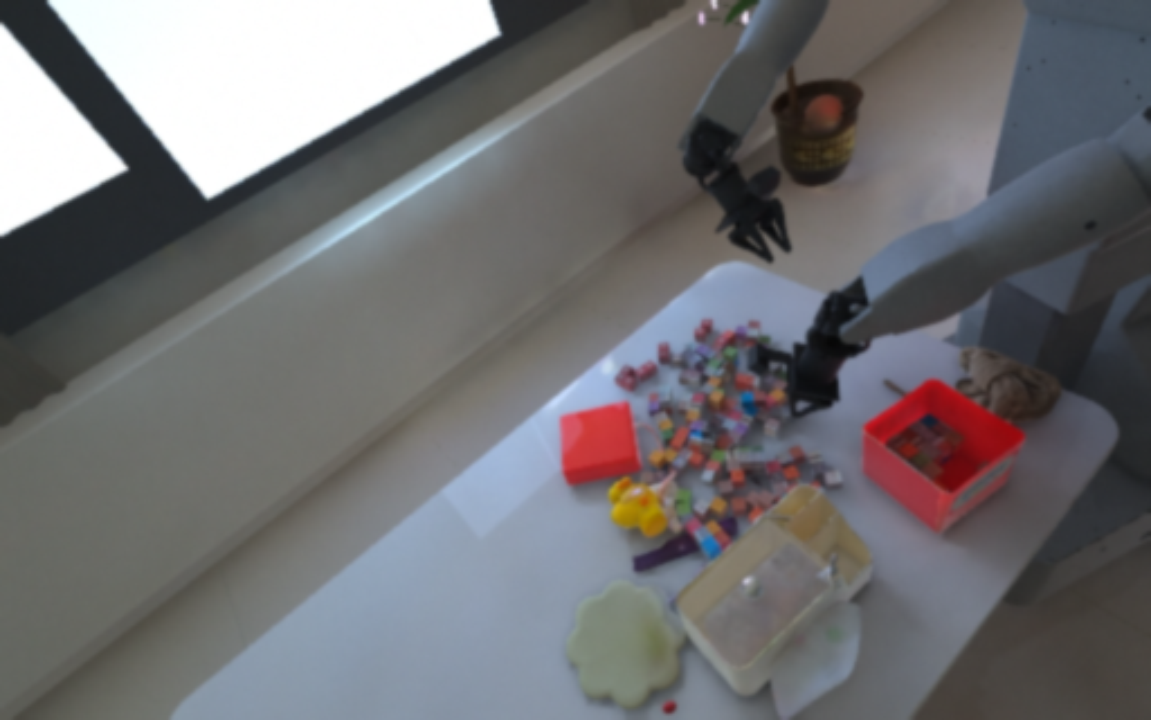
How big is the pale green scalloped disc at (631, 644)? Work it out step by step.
Real span: about 15.3 cm
Opposite edges: (572, 632), (678, 655)
Apparent span = sqrt((678 - 572)^2 + (655 - 632)^2) = 108 px
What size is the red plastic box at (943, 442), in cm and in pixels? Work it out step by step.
Real span: about 16.9 cm
Opposite edges: (897, 499), (975, 404)
Apparent span = sqrt((975 - 897)^2 + (499 - 404)^2) = 123 px
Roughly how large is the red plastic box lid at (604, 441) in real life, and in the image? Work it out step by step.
Real span: about 13.2 cm
Opposite edges: (562, 450), (635, 435)
Apparent span = sqrt((635 - 562)^2 + (450 - 435)^2) = 75 px
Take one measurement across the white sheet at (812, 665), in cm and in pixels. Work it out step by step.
Real span: about 14.1 cm
Opposite edges: (775, 704), (860, 618)
Apparent span = sqrt((860 - 775)^2 + (704 - 618)^2) = 121 px
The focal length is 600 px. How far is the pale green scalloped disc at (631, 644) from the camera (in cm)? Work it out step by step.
Depth = focal length * real span / apparent span = 600 * 15.3 / 108 = 85.0 cm
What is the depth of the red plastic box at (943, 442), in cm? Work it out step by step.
Depth = focal length * real span / apparent span = 600 * 16.9 / 123 = 82.4 cm
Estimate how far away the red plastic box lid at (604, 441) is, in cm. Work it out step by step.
Depth = focal length * real span / apparent span = 600 * 13.2 / 75 = 105.6 cm
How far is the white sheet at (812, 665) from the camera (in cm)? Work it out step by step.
Depth = focal length * real span / apparent span = 600 * 14.1 / 121 = 69.9 cm
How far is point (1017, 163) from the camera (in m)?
0.835
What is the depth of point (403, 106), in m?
1.752
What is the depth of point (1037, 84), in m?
0.759
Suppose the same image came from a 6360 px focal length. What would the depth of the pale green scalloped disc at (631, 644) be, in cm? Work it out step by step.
Depth = focal length * real span / apparent span = 6360 * 15.3 / 108 = 901.0 cm
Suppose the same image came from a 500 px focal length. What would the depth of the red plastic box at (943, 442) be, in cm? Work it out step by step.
Depth = focal length * real span / apparent span = 500 * 16.9 / 123 = 68.7 cm
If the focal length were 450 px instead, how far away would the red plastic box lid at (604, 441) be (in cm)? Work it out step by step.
Depth = focal length * real span / apparent span = 450 * 13.2 / 75 = 79.2 cm
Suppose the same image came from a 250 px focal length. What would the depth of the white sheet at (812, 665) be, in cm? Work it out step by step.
Depth = focal length * real span / apparent span = 250 * 14.1 / 121 = 29.1 cm
